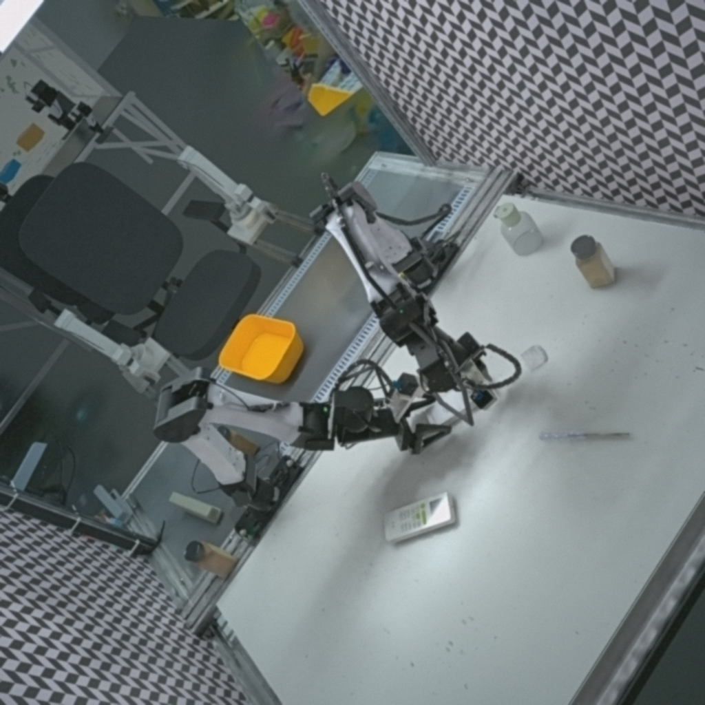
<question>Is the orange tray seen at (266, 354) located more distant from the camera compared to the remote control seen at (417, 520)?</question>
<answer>Yes.</answer>
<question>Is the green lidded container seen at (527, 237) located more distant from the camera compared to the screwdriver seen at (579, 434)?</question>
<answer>Yes.</answer>
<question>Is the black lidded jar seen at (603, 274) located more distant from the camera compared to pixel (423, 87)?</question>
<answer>No.</answer>
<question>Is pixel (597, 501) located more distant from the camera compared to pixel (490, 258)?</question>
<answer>No.</answer>
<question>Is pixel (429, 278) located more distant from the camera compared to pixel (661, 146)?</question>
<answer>Yes.</answer>
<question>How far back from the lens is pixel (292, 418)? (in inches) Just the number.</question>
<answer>47.1</answer>
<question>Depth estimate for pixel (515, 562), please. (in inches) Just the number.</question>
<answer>41.9</answer>
